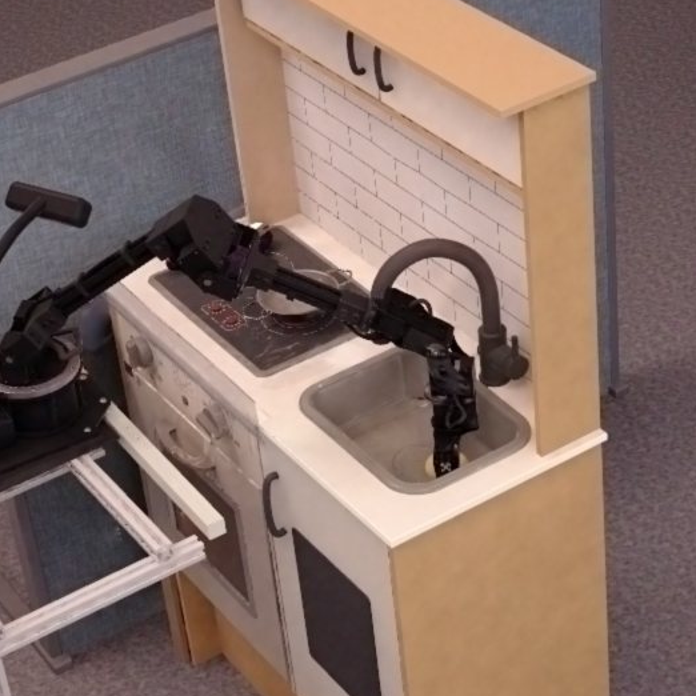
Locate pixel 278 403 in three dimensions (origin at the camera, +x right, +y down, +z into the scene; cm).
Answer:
(-7.9, 6.2, 229.0)

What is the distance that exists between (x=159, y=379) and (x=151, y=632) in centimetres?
57.6

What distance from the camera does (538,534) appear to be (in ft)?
7.264

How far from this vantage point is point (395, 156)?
234.8cm

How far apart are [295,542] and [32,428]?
32.6 cm

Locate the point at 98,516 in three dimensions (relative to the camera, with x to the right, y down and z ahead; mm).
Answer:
(-347, 234, 2829)

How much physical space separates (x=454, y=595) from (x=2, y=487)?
0.501m

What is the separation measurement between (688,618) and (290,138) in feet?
2.957

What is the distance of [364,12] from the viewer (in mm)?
2101

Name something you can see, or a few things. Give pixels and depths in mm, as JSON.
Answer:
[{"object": "oven knob", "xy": [219, 427], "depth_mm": 2358}]

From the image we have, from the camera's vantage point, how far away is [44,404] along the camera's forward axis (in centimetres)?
223.1

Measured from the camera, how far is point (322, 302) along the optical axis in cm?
213.6

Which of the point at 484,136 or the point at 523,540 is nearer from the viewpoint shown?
the point at 484,136

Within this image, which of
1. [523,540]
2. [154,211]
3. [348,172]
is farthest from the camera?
[154,211]

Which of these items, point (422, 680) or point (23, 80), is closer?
point (422, 680)

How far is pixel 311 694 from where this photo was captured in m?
2.482

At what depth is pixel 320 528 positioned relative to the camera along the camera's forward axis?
7.369 feet

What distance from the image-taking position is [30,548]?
2.784 meters
